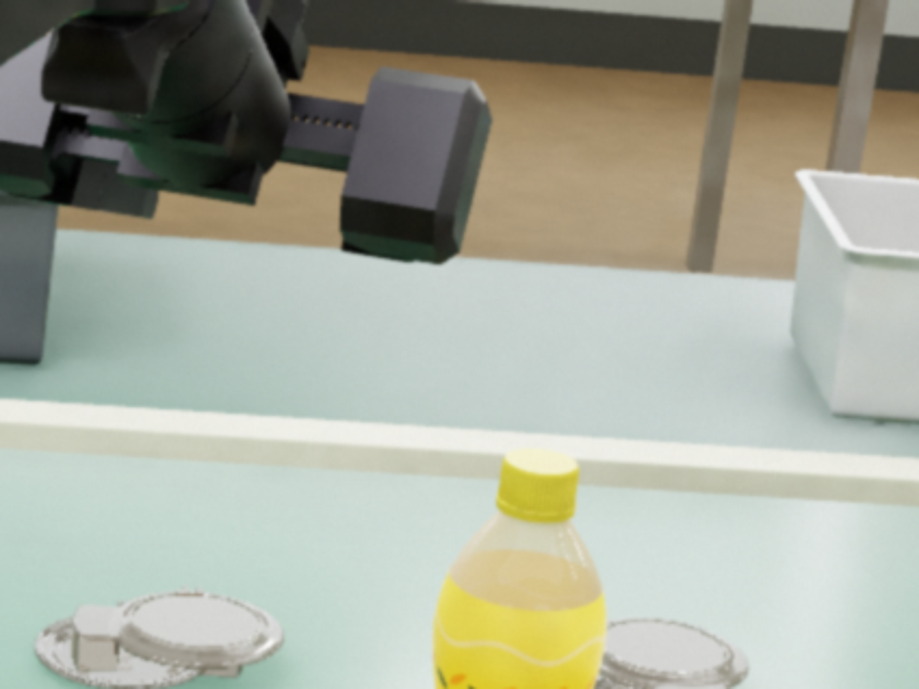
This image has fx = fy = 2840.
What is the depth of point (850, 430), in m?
1.869
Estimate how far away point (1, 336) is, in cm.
181.9
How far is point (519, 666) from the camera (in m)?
1.123
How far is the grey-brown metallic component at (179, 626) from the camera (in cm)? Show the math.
Real size ≈ 10.8 cm
Edges: (73, 629), (279, 625)
Size in the image = √((279 - 73)² + (629 - 625)²) = 206 px
Distance = focal length · real size / size in the image = 2840 · 10.8 / 206 = 148.9 cm
